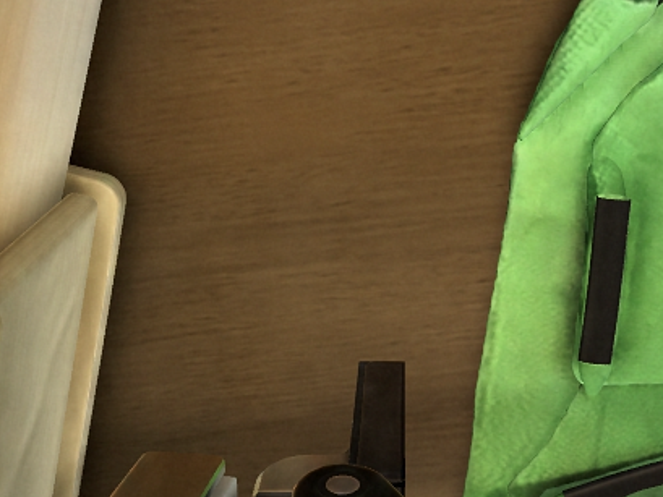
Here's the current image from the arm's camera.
Query: Please tell me the depth of the point at (72, 112) as seen from the camera. (Unit: centimeters)
Result: around 28.2cm
Query: Taking depth into account, what's the distance between the point at (352, 311) and the point at (72, 112)? (Unit: centimeters)
Result: around 10.0cm
Query: From this vantage point, how far off is the point at (352, 311)? (Unit: centimeters)
Result: around 31.2cm
Query: Camera-to-point at (239, 429) range? (Unit: centimeters)
Result: around 32.9cm
